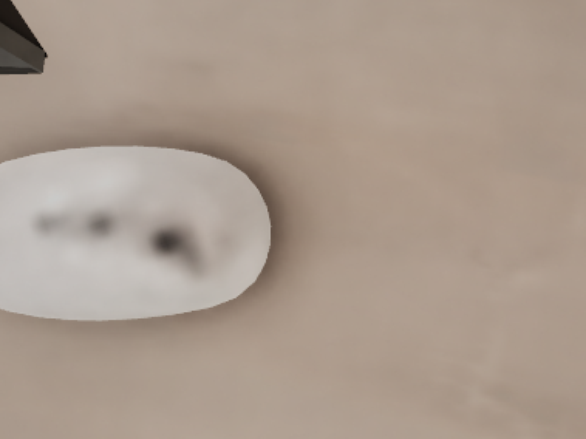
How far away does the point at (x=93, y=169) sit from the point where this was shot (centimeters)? That's 16.6 cm.
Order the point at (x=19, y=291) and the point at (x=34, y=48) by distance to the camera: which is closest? The point at (x=34, y=48).
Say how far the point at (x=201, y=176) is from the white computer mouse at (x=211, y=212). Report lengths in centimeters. 1.3 cm or so.
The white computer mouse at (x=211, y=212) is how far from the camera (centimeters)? The depth is 16.5 cm.
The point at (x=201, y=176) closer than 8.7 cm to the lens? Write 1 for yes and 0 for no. 0
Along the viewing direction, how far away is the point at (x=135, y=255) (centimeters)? 16.4 cm.
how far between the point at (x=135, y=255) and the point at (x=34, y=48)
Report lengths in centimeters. Best guess: 6.8 cm.
